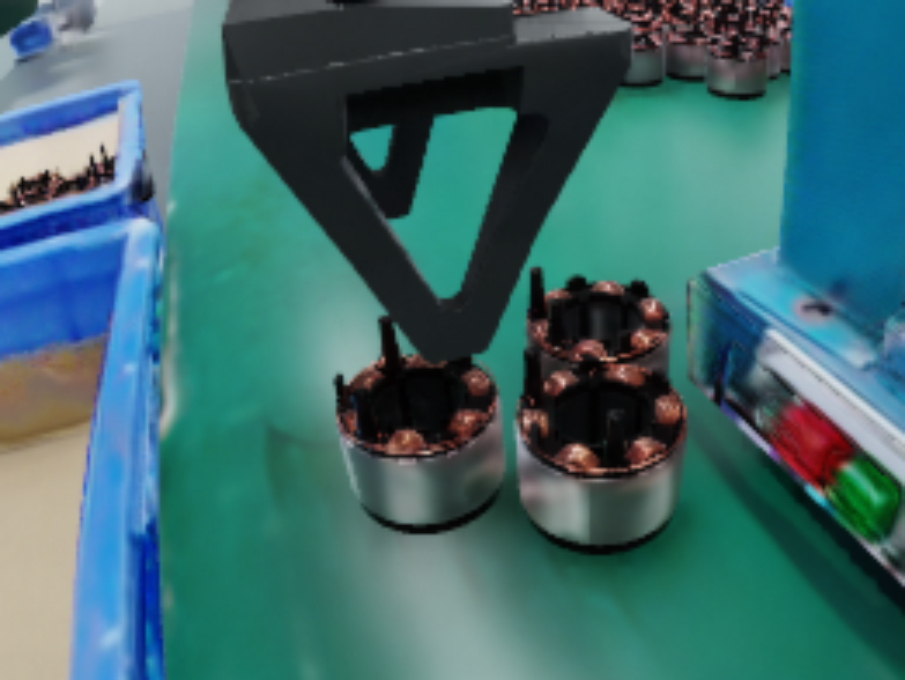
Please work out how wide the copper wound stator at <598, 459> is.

4.6 centimeters.

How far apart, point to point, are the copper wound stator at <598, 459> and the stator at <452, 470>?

4.1 centimeters.

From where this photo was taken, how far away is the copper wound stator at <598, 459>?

20.4 centimeters.

